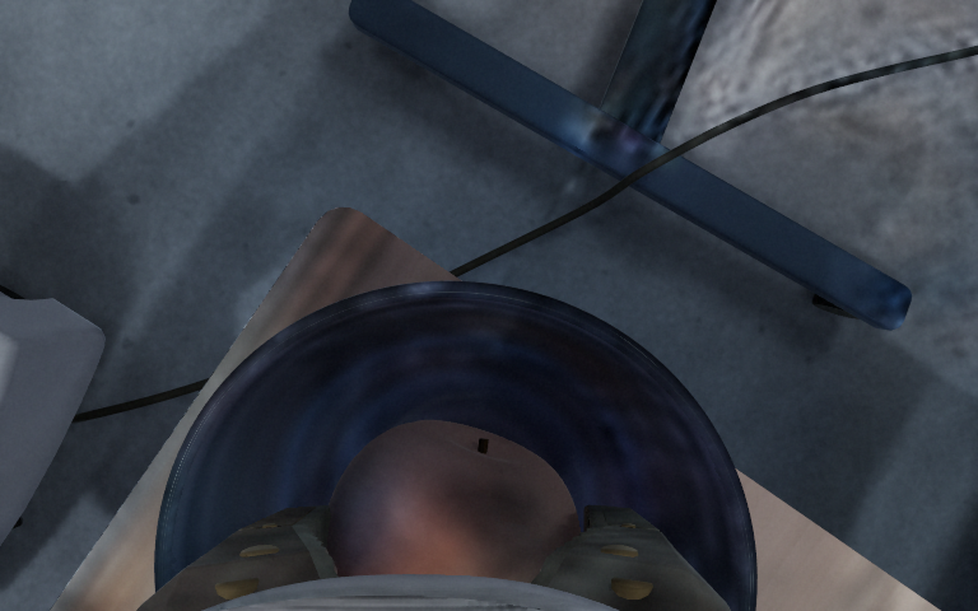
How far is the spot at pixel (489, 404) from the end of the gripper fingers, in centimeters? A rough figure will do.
5
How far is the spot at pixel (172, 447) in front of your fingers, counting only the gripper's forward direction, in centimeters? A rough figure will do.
5
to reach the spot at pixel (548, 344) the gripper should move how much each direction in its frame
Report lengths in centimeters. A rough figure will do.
3 right, 6 up and 1 forward
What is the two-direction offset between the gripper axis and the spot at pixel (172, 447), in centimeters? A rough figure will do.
10 left and 2 up
